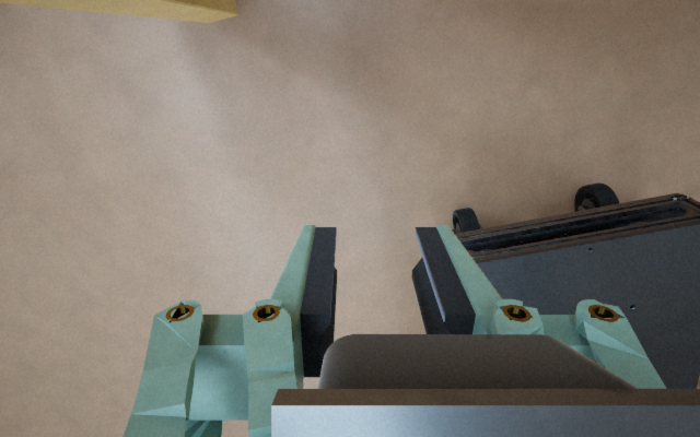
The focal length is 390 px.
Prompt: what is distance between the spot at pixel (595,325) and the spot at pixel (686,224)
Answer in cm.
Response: ~90.5 centimeters

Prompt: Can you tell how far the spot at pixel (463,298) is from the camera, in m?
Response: ~0.104 meters

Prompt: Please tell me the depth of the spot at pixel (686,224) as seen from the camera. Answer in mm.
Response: ~765 millimeters

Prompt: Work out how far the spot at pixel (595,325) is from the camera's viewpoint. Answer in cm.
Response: ~8.6 centimeters

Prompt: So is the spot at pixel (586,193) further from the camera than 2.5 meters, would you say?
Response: no

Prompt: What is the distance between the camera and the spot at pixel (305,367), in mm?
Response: ~105 millimeters

